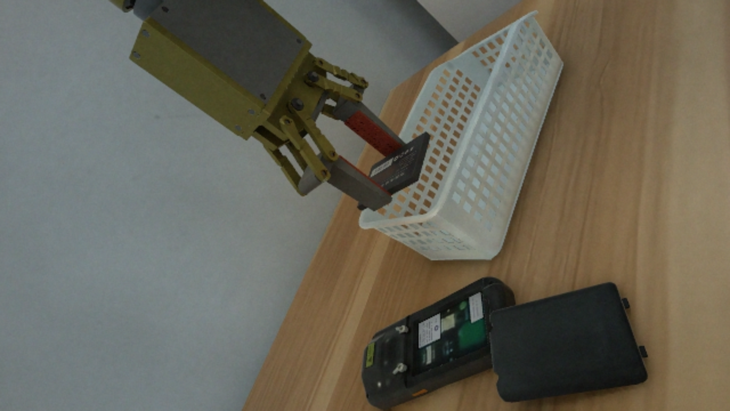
* **depth offset the white plastic basket at x=510, y=109 relative to the black battery cover at x=528, y=353:** 5.1 inches
* **additional distance the spot at pixel x=84, y=393 beyond the spot at pixel x=548, y=186:** 5.2 inches
* **depth to the spot at pixel x=403, y=45:** 37.8 inches
* **the spot at pixel x=689, y=98 depth (from camera):** 12.9 inches
